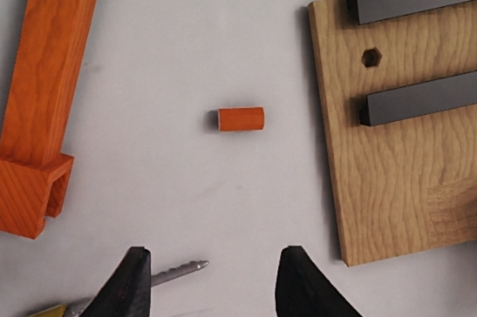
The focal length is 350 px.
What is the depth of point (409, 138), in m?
0.184
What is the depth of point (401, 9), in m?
0.160
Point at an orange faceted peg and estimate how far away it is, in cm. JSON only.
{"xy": [230, 117], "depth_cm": 17.4}
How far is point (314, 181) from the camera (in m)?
0.196
